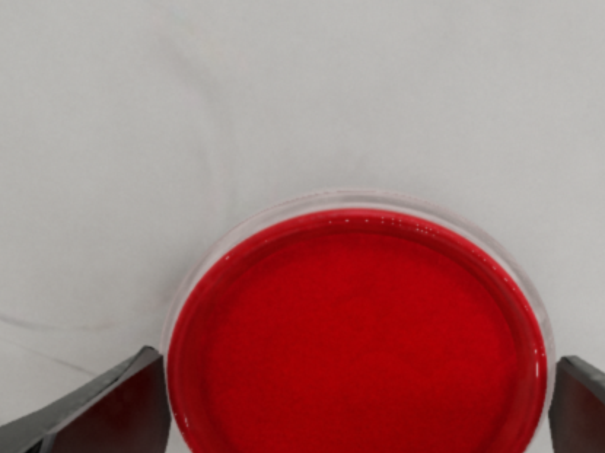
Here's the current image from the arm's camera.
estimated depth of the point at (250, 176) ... 7 inches.
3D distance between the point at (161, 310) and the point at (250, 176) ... 2 inches.
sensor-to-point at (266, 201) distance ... 7 inches.
